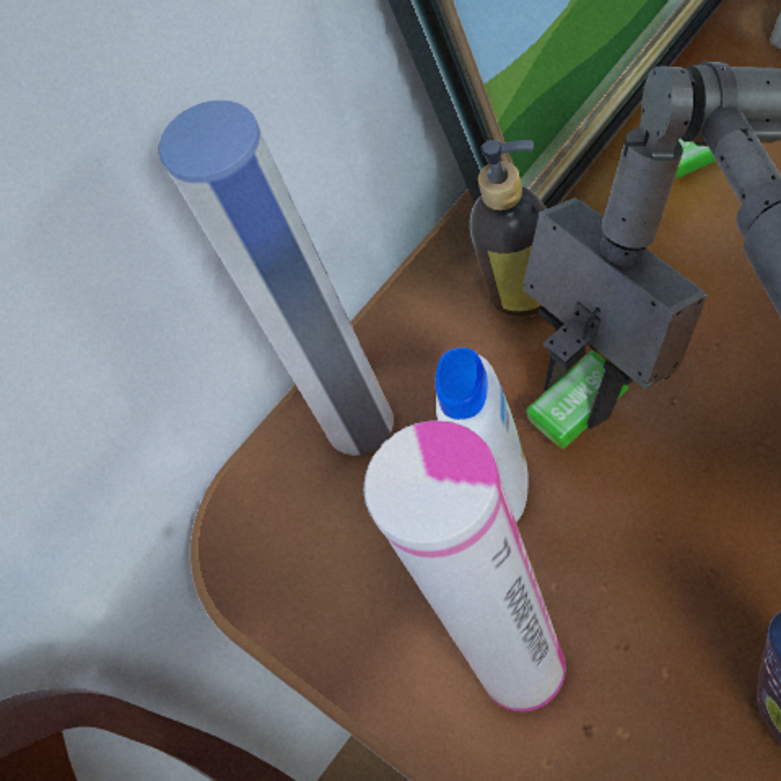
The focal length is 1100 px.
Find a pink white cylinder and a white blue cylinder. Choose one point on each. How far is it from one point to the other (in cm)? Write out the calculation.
Pink white cylinder: at (518, 641), depth ≈ 74.6 cm
White blue cylinder: at (262, 246), depth ≈ 76.8 cm
Difference across the image ≈ 32.6 cm
Depth difference = 76.8 − 74.6 = 2.2 cm
Distance = √(difference across the image² + depth difference²) = √(32.6² + 2.2²) = 32.7 cm
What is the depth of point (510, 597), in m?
0.68
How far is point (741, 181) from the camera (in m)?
0.73
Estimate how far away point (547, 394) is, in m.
0.99
